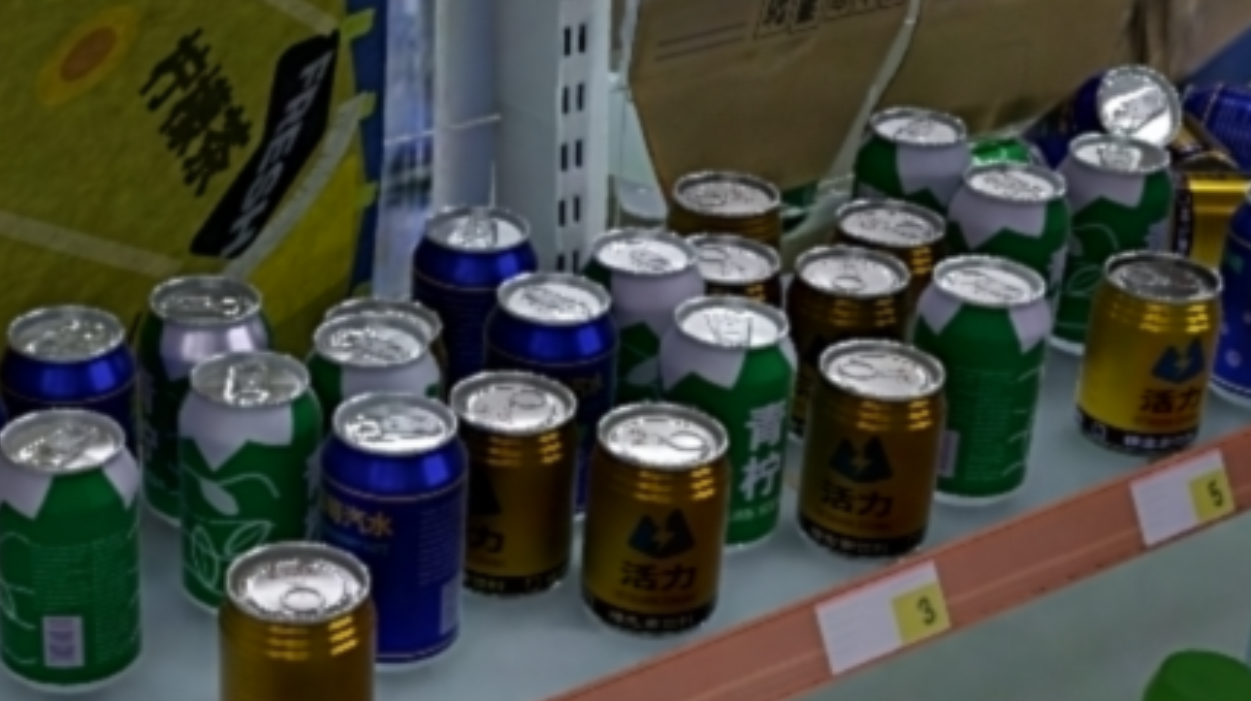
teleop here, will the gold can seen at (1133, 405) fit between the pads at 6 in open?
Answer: Yes
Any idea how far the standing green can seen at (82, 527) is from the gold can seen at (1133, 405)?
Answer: 22.7 in
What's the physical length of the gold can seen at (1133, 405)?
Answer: 4.3 in
